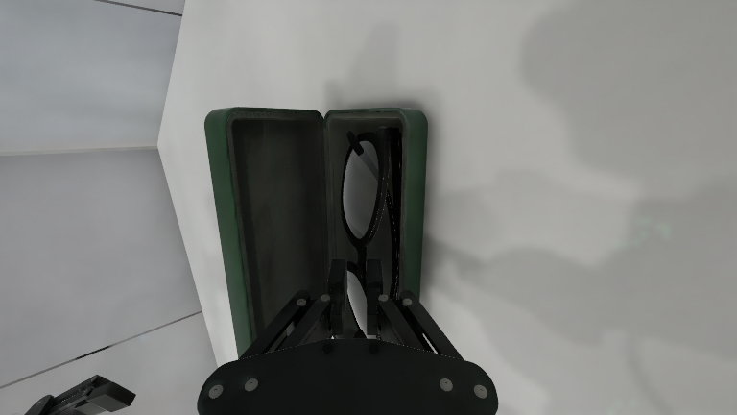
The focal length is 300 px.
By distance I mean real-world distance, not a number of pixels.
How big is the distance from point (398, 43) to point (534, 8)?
0.062m

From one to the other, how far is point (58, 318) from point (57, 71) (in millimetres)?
434

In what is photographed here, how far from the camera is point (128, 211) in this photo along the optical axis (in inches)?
25.84

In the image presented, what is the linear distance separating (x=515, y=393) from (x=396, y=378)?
79 millimetres

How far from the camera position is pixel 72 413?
204 mm

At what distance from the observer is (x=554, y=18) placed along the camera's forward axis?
0.100 m

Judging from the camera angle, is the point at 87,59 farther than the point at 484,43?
Yes

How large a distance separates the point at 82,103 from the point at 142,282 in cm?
36.1

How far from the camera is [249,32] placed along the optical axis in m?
0.260

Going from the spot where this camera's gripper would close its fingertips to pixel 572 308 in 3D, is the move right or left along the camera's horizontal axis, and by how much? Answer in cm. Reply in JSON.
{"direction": "right", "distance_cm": 8.2}

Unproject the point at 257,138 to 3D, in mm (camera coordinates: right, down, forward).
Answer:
(-58, -36, 157)

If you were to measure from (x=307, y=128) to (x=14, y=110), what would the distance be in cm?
59.3

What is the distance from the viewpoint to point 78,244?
593 mm

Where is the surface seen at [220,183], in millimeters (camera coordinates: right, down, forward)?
(-68, -11, 137)

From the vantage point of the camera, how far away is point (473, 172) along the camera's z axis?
13.2 cm

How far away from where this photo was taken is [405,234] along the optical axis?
5.74 inches

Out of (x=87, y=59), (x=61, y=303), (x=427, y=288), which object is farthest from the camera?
(x=61, y=303)

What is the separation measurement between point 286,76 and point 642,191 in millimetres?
222

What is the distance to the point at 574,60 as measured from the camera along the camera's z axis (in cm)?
9.8

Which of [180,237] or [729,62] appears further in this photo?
[180,237]

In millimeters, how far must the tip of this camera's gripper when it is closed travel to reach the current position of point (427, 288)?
40

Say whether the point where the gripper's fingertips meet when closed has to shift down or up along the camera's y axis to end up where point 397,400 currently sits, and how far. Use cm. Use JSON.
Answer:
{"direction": "down", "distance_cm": 2.3}

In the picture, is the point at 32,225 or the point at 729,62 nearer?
the point at 729,62

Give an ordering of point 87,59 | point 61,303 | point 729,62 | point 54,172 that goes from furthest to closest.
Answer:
point 54,172
point 61,303
point 87,59
point 729,62

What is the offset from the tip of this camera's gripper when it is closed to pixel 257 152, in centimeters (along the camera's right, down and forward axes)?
(-5.3, -6.3, 0.2)

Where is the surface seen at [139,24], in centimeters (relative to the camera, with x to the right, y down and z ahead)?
(-29.0, -23.2, 38.1)

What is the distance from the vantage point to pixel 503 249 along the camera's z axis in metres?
0.128
